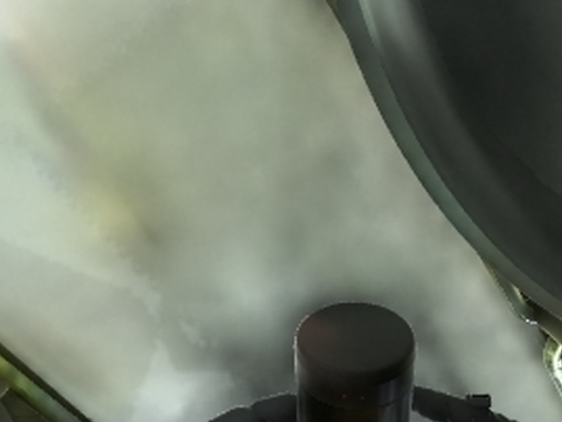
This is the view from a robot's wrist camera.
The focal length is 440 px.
Check which of the spot at 558,299 and the spice mill at pixel 331,358 is farther from the camera.
the spice mill at pixel 331,358

So how far away from us is the spot at 59,201 in this picture?
about 15.8 cm

Between the spot at 303,274 and the spot at 166,420, which is further from where the shot was taken?
the spot at 166,420

How much distance separates the camera from the spot at 222,318?
about 17.1 cm

Work out how far the spot at 337,270 is from the spice mill at pixel 331,358.
about 3.7 cm

Can you tell how far the spot at 124,172 is from the camera?
about 15.4 cm

